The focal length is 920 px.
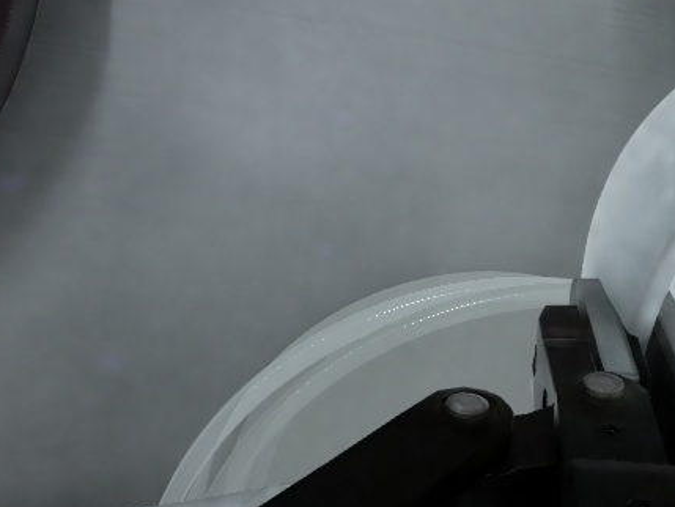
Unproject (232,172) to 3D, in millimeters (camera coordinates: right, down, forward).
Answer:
(-39, -30, 347)

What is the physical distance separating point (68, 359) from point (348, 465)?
0.936 ft

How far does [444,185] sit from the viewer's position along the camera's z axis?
1.161 ft

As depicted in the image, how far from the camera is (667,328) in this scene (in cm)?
13.8

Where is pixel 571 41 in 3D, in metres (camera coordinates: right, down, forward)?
(0.088, -0.079, 0.337)

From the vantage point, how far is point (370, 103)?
1.118ft

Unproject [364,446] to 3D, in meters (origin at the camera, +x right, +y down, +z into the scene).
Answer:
(0.003, 0.022, 0.108)

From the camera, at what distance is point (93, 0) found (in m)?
0.322

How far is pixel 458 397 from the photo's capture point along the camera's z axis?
0.377 feet

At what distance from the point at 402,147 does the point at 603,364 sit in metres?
0.225

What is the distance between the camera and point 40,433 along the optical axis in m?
0.381

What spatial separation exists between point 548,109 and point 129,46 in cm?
15.5

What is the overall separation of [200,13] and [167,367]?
13.9cm

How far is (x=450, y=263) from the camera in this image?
1.201ft

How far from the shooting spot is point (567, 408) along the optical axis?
0.115 m

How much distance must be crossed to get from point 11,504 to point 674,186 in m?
0.332

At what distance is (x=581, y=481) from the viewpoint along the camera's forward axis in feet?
0.311
